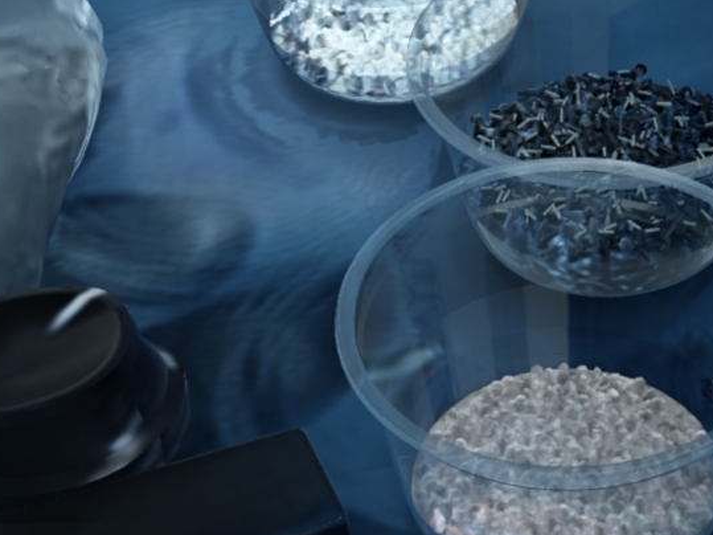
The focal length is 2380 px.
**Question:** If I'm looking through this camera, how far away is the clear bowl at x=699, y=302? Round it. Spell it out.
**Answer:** seventy-five centimetres

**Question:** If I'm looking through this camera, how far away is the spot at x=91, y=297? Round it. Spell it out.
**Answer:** seventy-six centimetres

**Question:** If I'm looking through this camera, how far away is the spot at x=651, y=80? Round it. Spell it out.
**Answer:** eighty-six centimetres

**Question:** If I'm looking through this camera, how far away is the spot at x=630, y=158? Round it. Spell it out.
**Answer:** eighty-two centimetres

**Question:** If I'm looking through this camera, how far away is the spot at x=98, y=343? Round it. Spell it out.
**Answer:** seventy-five centimetres

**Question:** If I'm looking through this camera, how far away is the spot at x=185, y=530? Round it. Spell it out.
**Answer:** seventy-two centimetres

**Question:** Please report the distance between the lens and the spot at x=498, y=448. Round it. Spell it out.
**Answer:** seventy-five centimetres

